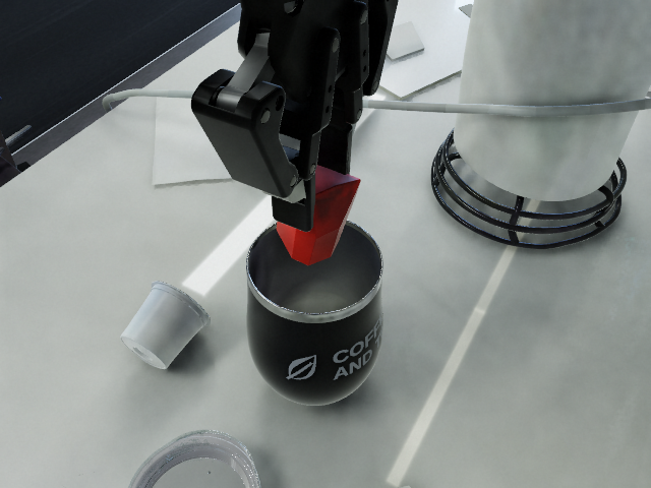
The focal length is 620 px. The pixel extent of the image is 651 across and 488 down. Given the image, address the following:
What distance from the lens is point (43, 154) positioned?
6.518 feet

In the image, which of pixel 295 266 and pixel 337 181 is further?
pixel 295 266

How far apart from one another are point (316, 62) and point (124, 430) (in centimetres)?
28.6

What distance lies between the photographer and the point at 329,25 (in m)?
0.248

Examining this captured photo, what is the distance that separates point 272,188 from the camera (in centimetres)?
25.7

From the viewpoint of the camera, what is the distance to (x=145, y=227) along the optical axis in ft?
1.778

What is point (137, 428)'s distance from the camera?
1.349 ft

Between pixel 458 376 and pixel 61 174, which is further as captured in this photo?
pixel 61 174

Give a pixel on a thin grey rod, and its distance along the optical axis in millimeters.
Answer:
(626, 107), 428 millimeters

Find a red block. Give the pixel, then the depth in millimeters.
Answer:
(340, 202), 320 millimeters

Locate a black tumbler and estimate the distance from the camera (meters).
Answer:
(302, 357), 0.358 meters

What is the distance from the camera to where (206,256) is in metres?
0.519

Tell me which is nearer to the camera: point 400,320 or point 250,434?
point 250,434

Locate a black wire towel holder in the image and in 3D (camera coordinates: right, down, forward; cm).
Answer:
(602,206), at (23.0, -3.1, 51.6)

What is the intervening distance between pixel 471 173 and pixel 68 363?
1.278 feet

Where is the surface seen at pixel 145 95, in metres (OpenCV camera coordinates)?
(-0.179, -0.149, 0.621)

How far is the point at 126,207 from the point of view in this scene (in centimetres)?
55.9

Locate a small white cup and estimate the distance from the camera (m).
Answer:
(172,315), 0.423 m

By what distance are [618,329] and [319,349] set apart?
0.254 meters

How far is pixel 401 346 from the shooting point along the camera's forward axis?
18.06 inches

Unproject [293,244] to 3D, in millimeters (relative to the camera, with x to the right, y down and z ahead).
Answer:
(-17, 0, 331)

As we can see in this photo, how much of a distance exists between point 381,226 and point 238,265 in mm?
130
